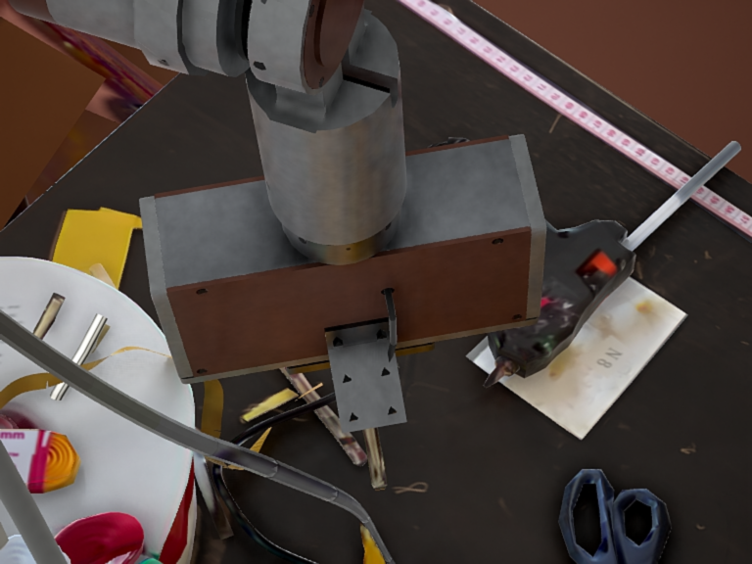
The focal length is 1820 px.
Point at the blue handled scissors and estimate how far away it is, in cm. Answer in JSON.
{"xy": [610, 550], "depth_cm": 88.9}
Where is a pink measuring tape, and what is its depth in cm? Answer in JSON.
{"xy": [482, 51], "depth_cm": 105.5}
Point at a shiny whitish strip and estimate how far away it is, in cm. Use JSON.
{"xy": [378, 479], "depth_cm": 82.4}
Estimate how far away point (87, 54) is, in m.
1.467
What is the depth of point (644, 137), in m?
1.025
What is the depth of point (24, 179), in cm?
136.0
